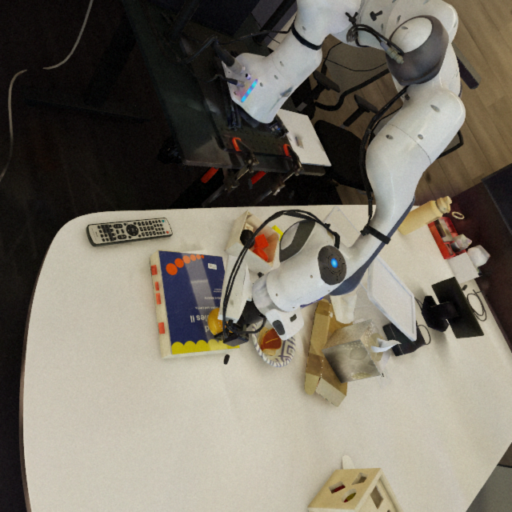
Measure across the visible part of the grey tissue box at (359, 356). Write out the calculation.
Actual size ≈ 16.1 cm
Edges: (342, 327), (371, 376)
Apparent size = √((371 - 342)² + (376 - 327)²) = 57 px
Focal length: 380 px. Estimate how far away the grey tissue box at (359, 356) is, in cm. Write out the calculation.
Distance from the camera = focal length × actual size / apparent size = 380 × 16.1 / 57 = 107.3 cm
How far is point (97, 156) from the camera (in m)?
1.850
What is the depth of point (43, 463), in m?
0.622
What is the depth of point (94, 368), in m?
0.730
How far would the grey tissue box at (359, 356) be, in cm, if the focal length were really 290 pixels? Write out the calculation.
Distance from the camera = focal length × actual size / apparent size = 290 × 16.1 / 57 = 81.9 cm
